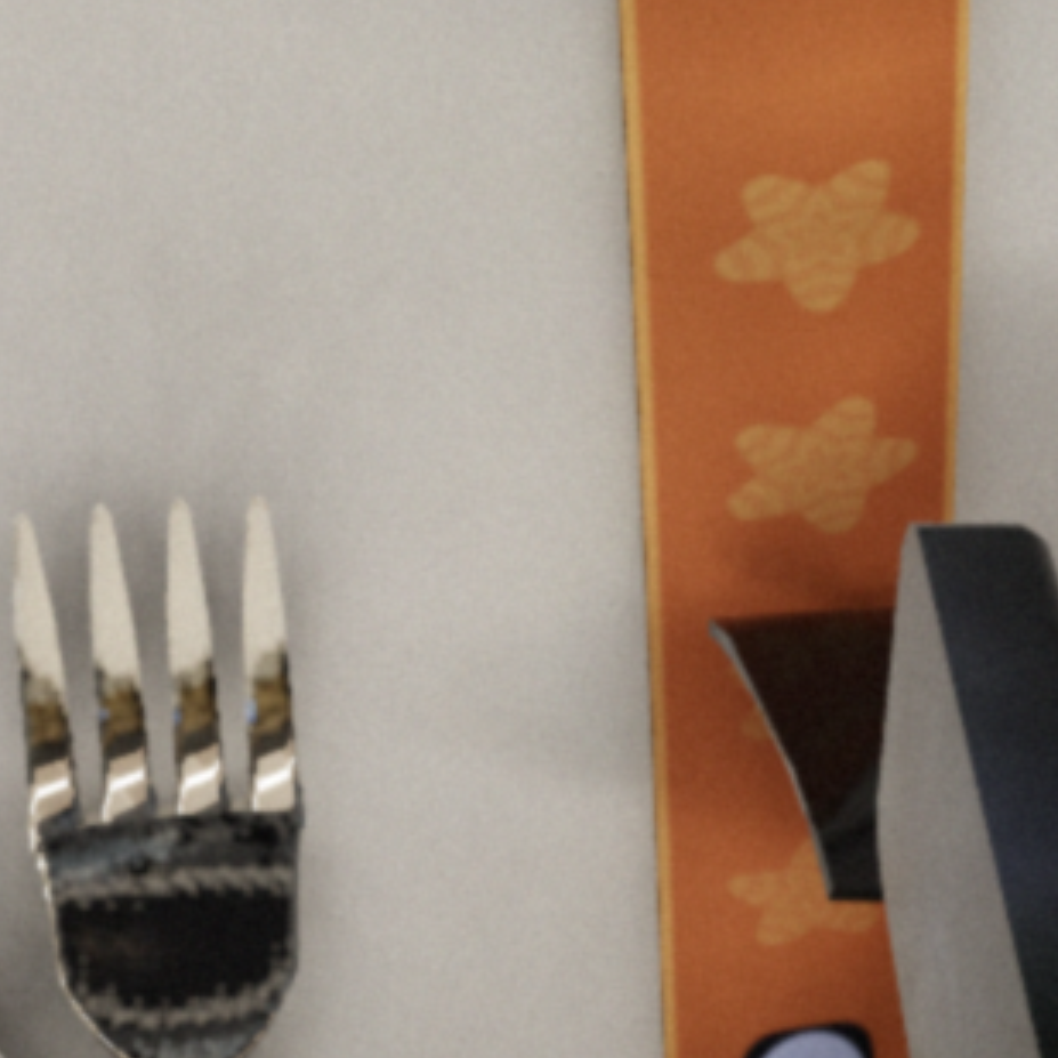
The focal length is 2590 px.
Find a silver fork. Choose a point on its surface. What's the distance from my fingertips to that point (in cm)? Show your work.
Where the fingertips would meet: at (387, 655), depth ≈ 12.8 cm
Silver fork: at (196, 987), depth ≈ 23.9 cm
Forward = object depth - fingertip depth = 23.9 - 12.8 = 11.1 cm
Right of the fingertips ≈ -2.2 cm
Down from the fingertips ≈ 3.5 cm
Total distance = √(forward² + right² + down²) = √(11.1² + (-2.2)² + 3.5²) = 11.8 cm
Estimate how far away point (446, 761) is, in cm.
23.8
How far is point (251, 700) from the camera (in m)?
0.227
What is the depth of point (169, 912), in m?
0.237
